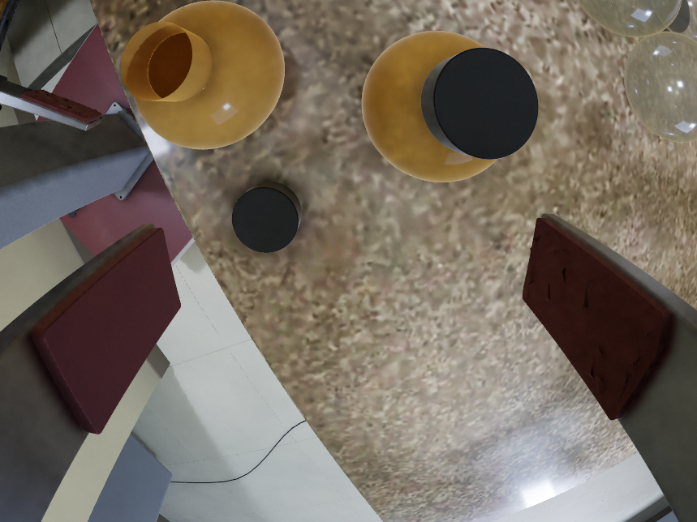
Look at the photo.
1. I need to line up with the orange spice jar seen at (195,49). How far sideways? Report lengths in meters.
0.056 to the left
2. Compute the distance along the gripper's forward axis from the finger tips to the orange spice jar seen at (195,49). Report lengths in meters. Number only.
0.061
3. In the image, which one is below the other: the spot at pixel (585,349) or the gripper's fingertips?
the spot at pixel (585,349)
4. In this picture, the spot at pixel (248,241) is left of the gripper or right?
left
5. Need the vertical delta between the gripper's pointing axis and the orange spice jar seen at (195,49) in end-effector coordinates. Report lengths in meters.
0.059 up
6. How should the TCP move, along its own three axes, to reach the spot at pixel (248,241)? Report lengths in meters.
0.059 to the left, 0.046 down, 0.131 forward
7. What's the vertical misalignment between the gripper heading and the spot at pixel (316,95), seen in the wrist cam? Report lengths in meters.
0.041 up
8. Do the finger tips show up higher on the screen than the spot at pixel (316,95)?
no
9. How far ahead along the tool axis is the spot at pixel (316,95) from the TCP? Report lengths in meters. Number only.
0.155
